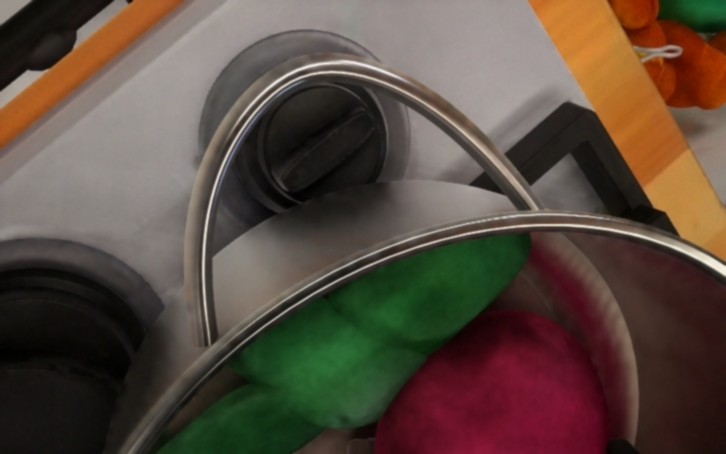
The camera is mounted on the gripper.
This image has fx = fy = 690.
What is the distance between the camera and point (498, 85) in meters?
0.173
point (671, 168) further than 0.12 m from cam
Yes.
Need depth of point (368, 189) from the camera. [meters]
0.131
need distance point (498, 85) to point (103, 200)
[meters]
0.098
